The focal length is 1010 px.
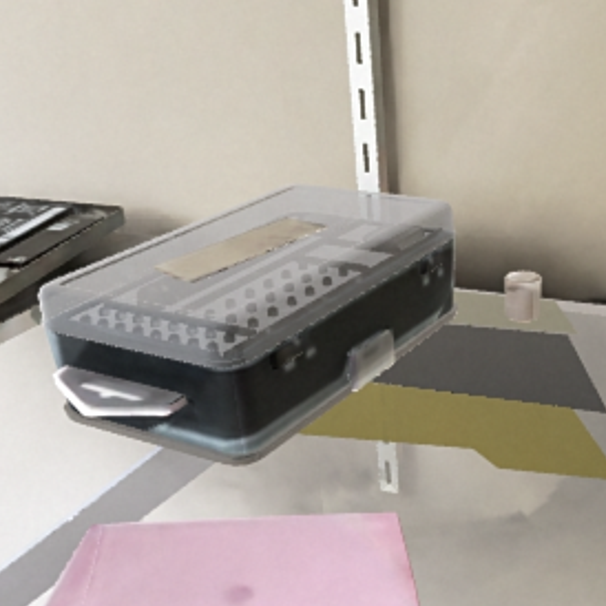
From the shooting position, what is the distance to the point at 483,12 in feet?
1.506

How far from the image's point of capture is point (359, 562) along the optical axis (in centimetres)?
28.8

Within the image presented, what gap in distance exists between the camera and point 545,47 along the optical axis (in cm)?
44.9

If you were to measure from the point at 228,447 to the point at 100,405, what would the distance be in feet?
0.147

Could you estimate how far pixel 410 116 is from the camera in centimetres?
49.4

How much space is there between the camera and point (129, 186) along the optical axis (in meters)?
0.601

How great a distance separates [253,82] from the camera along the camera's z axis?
0.534 m

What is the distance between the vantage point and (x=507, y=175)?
1.567ft

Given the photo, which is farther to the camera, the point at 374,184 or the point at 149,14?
the point at 149,14

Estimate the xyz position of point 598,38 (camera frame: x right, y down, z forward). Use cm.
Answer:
(12.8, -11.4, 43.5)

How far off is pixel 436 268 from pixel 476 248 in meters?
0.071

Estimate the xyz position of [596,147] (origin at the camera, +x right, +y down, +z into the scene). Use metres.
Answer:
(0.133, -0.071, 0.451)

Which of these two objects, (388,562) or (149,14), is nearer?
(388,562)

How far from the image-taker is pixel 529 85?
458 millimetres

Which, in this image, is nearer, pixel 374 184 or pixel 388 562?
pixel 388 562

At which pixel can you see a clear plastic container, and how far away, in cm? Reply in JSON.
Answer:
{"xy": [262, 359], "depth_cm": 34.4}

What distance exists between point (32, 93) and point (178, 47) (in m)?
0.109
